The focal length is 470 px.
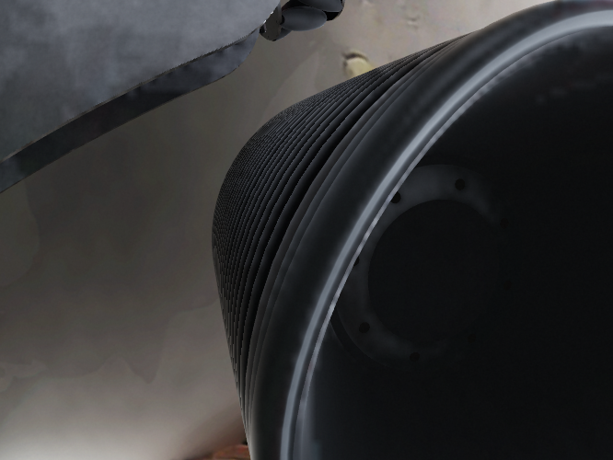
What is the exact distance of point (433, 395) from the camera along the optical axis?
32.5 centimetres

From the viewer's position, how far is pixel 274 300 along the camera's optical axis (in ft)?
0.41

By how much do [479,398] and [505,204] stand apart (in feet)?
0.48

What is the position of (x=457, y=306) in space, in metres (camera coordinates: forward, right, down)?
(0.325, 0.111, 0.055)

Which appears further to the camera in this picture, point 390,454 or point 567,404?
point 567,404

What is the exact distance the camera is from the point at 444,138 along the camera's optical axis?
264 mm

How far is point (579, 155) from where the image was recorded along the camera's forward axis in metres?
0.25

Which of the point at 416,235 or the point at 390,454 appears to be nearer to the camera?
the point at 390,454

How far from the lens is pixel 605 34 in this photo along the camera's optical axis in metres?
0.12

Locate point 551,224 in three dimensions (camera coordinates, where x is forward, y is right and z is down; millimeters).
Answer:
(313, 180, -7)

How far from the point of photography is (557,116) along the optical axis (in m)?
0.22

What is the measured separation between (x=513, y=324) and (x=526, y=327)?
0.01 metres

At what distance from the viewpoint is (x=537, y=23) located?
0.11 m

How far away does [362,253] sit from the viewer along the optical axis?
310 millimetres

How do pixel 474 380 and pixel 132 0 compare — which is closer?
pixel 132 0

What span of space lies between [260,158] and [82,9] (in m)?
0.17

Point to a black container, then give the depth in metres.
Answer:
(531, 353), 0.321 metres

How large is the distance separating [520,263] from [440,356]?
0.318ft
